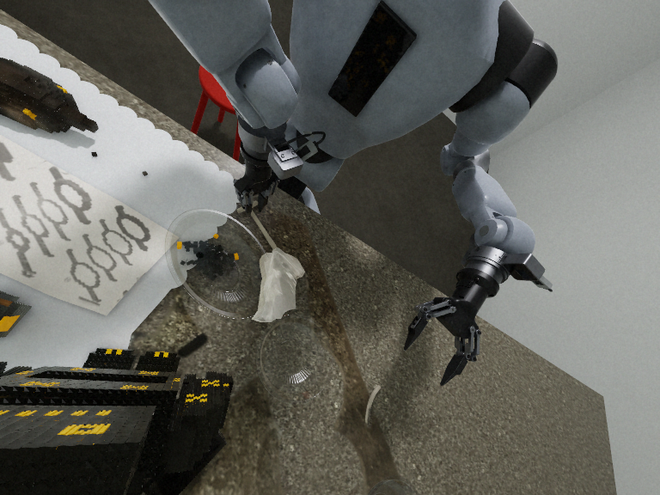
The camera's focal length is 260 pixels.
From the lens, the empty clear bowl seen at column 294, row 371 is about 22.2 inches away.
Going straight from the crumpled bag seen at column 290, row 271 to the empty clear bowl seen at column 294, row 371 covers 8.7 inches.
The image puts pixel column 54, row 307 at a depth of 16.6 inches.
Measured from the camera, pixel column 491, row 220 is 19.4 inches away.
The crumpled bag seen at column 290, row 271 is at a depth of 21.9 inches.
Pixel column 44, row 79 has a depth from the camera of 18.5 inches.
